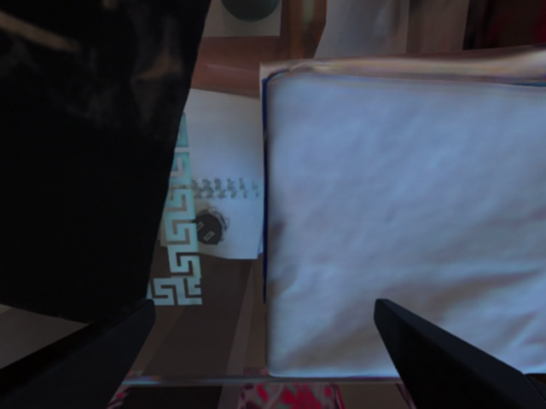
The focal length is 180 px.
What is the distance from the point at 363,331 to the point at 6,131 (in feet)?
1.181

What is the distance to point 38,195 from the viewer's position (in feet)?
0.585

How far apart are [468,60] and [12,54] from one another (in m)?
0.379

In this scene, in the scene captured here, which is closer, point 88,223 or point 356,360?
point 356,360

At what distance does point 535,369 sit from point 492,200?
0.160 m

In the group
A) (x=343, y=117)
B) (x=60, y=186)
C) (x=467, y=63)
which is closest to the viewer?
(x=343, y=117)

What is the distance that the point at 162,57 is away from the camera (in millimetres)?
157

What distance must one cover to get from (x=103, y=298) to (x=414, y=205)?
30.8cm

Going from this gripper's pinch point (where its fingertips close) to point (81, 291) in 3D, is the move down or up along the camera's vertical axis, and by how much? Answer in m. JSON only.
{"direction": "down", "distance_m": 0.051}

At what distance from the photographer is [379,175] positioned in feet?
0.423

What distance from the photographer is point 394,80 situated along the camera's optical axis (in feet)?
0.400

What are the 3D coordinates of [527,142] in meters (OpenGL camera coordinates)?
(0.175, 0.043, -0.127)

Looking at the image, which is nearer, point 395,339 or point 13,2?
point 395,339

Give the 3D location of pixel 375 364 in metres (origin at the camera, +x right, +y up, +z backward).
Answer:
(0.084, -0.131, -0.151)

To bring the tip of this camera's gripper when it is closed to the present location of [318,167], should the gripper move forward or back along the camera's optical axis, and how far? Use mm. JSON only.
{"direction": "forward", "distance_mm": 55}

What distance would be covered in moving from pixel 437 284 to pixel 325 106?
0.160m

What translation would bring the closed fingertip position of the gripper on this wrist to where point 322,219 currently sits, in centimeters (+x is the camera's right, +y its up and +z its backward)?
(4.0, 3.1, -6.1)

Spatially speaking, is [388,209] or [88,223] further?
[88,223]

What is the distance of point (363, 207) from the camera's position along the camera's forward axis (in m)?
0.133

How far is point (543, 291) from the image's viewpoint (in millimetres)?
143

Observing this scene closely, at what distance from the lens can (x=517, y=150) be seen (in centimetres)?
12.7

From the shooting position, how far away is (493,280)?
142 millimetres

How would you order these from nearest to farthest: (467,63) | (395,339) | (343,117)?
(395,339)
(343,117)
(467,63)

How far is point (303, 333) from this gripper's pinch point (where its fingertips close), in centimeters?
10.4

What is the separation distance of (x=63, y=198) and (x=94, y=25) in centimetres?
15.5

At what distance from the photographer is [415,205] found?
13.3cm

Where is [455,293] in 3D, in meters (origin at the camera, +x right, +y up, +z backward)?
(0.143, -0.070, -0.144)
